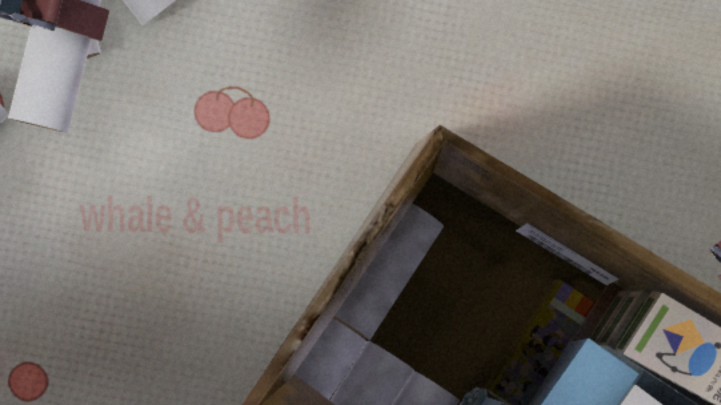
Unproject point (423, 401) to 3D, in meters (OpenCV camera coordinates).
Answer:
(0.046, 0.146, 2.108)

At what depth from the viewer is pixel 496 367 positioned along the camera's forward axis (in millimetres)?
2155

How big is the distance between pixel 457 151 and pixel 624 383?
0.204m

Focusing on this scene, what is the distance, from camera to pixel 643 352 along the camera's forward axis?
78.73 inches

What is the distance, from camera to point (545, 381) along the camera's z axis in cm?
210.7

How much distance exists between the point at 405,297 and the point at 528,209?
0.158 m

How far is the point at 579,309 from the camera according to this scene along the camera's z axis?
2.132 metres

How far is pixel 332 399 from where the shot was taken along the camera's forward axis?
211.6 centimetres

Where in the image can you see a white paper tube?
(36, 85)

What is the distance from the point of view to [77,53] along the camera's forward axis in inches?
73.60

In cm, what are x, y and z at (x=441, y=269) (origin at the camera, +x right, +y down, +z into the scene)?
(6.1, 5.0, 215.4)

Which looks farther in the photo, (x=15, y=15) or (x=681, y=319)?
(x=681, y=319)

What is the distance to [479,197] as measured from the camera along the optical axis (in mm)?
2086

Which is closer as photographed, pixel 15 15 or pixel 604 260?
pixel 15 15

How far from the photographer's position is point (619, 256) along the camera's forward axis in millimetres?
2017

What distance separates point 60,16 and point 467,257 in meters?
0.447

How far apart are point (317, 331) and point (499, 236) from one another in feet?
0.651
